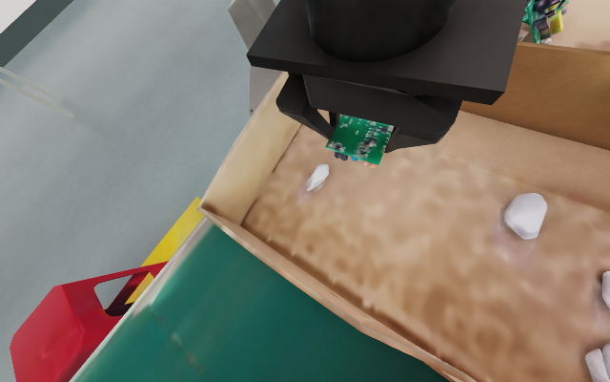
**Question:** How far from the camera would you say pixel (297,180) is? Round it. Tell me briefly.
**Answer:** Roughly 0.24 m.

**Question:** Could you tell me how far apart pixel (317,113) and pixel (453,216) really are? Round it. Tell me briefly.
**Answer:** It comes to 0.17 m.

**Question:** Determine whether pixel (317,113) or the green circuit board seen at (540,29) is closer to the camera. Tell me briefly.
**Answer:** Pixel (317,113) is closer.

